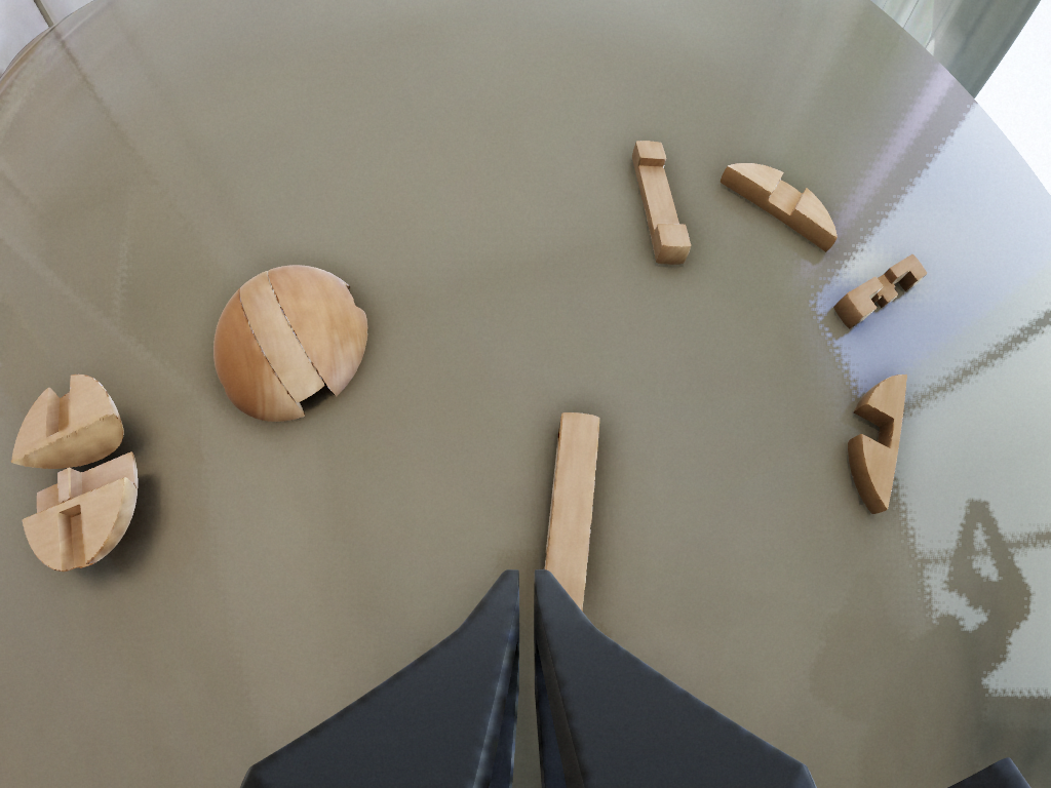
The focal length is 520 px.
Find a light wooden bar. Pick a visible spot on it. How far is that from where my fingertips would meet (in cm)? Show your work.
Where the fingertips would meet: pixel (526, 593), depth ~ 10.5 cm
Light wooden bar: pixel (576, 496), depth ~ 14.1 cm
Ahead = object depth - fingertip depth = 14.1 - 10.5 = 3.6 cm
Right of the fingertips ~ 1.4 cm
Down from the fingertips ~ -1.4 cm
Distance = sqrt(ahead**2 + right**2 + down**2) = sqrt(3.6**2 + 1.4**2 + (-1.4)**2) = 4.1 cm
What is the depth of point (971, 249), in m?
0.198
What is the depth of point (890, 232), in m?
0.196
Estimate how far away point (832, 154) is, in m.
0.214
